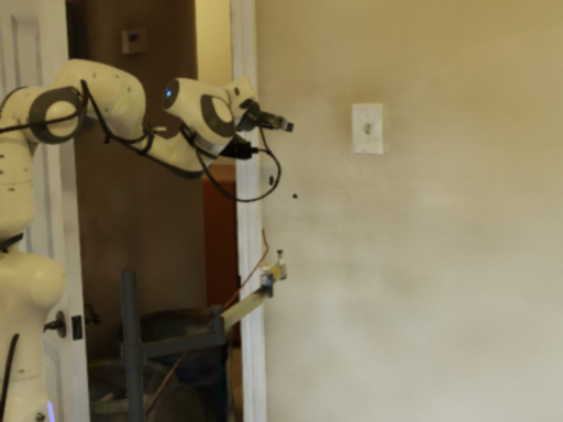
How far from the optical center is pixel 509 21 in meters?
2.83

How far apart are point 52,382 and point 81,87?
3.299 ft

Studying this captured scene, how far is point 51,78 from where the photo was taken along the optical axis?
2780 mm

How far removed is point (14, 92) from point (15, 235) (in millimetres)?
282

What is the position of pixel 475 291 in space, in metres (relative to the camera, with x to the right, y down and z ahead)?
(0.468, 0.195, 2.982)

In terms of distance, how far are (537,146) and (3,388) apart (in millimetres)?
1317

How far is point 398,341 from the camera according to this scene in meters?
3.09

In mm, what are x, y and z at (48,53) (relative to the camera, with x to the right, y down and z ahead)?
(-521, -354, 2774)

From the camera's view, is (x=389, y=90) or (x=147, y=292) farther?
(x=147, y=292)

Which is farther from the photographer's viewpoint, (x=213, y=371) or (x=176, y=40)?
(x=176, y=40)

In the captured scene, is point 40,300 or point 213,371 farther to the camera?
point 213,371

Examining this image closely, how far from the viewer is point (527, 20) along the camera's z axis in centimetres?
281.4

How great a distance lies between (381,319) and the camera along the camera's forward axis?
309.9 centimetres

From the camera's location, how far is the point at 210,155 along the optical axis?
2635 mm

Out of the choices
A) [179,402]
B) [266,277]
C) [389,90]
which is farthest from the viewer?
[179,402]

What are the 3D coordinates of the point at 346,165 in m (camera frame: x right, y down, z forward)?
(0.162, -0.113, 3.062)

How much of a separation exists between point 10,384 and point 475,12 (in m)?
1.34

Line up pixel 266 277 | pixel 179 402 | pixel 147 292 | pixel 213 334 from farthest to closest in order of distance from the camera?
pixel 147 292 > pixel 179 402 > pixel 266 277 > pixel 213 334

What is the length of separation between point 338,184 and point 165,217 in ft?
5.59

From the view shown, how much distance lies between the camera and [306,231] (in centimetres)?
314.1

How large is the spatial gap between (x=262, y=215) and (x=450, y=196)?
1.663ft

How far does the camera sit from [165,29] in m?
4.61

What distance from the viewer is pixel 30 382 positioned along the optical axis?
2.43 metres
